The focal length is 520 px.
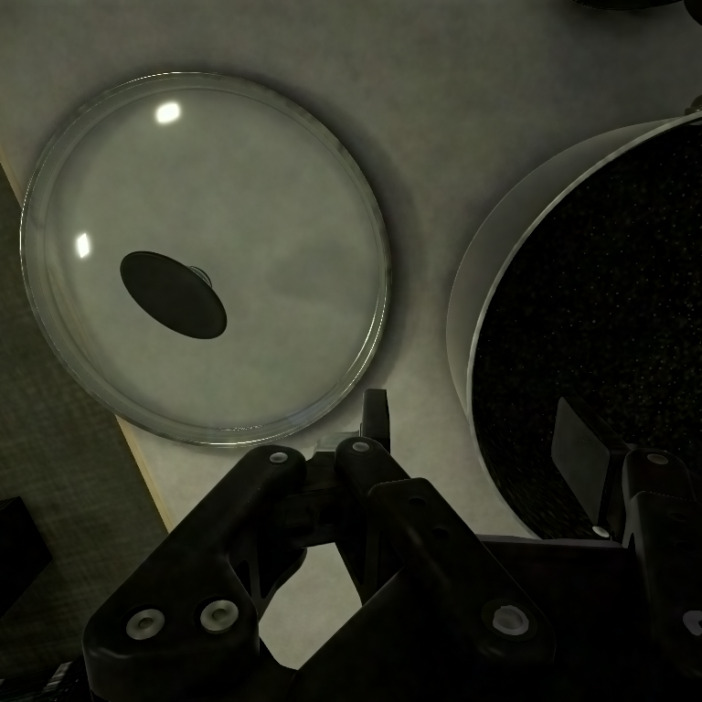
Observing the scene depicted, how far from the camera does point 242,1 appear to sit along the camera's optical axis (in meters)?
0.292

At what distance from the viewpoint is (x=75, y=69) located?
0.308 metres

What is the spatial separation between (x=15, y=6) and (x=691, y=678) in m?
0.408

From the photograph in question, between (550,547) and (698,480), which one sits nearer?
(550,547)

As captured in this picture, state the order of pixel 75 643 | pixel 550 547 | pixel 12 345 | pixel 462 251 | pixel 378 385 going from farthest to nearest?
pixel 75 643, pixel 12 345, pixel 378 385, pixel 462 251, pixel 550 547

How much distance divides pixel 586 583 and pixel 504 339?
26.6 centimetres

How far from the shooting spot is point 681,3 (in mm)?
278

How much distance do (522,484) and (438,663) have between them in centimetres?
25.4

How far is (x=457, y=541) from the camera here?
0.084 metres

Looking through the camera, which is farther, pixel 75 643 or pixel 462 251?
pixel 75 643

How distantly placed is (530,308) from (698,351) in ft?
0.364

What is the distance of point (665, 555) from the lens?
81 millimetres

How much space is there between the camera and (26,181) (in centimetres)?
33.0

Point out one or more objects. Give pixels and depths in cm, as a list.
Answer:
- clear glass lid (215, 229): 29.7 cm

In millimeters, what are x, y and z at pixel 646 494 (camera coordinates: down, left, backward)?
(27, -55, -98)

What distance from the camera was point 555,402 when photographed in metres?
0.350

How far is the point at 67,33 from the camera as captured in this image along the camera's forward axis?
0.302 meters

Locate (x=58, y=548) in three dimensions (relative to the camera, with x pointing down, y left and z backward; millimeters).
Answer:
(368, 544, -975)
